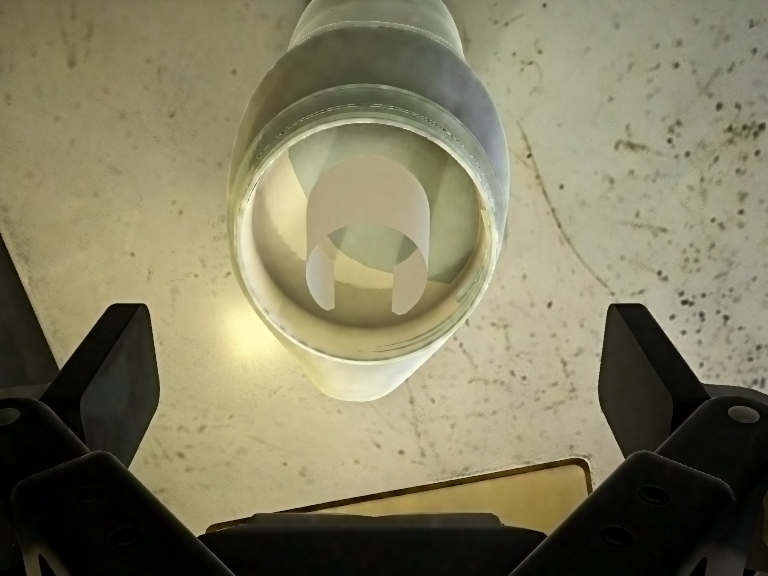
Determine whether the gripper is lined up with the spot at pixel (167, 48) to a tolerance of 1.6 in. no
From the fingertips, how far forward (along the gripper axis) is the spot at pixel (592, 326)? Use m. 0.236 m
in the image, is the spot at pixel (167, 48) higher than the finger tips yes
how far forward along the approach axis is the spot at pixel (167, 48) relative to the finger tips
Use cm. 23.0 cm
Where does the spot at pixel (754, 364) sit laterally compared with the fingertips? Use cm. 20.3 cm right
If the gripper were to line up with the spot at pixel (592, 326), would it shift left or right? right
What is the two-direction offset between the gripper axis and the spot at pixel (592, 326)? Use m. 0.112 m right, 0.116 m down
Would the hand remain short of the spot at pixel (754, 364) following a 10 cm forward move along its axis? yes
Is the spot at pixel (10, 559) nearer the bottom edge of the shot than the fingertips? yes
